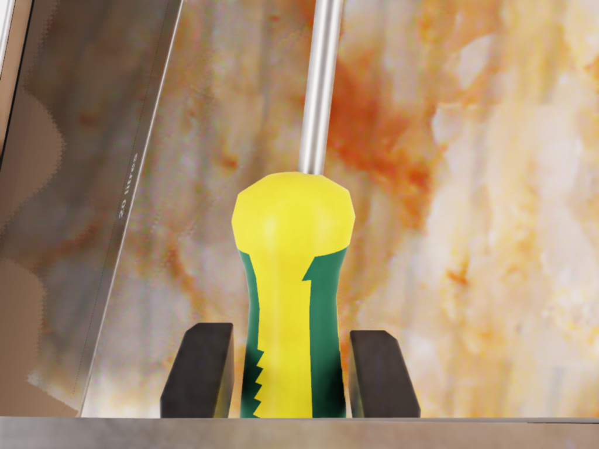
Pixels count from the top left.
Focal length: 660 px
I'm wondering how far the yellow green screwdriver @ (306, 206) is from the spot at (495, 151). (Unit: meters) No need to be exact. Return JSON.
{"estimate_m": 0.37}
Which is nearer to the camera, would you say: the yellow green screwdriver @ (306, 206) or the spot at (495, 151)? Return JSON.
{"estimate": "yellow green screwdriver @ (306, 206)"}
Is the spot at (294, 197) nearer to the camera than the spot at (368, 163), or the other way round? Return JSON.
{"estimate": "spot at (294, 197)"}
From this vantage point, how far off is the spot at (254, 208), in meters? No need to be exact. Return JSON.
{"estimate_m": 0.13}
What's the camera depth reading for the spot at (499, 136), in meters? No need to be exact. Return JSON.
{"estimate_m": 0.47}
